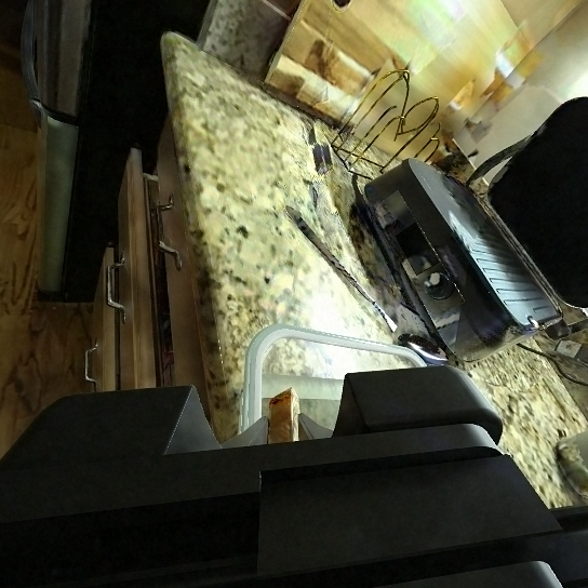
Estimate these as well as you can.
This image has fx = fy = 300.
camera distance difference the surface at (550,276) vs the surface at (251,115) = 7.6 cm
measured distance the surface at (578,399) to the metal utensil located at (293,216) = 60.7 cm
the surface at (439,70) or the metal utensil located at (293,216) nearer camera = the metal utensil located at (293,216)
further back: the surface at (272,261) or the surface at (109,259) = the surface at (109,259)
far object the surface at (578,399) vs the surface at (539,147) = the surface at (578,399)
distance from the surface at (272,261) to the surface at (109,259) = 61.3 cm
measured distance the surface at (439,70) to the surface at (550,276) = 43.4 cm
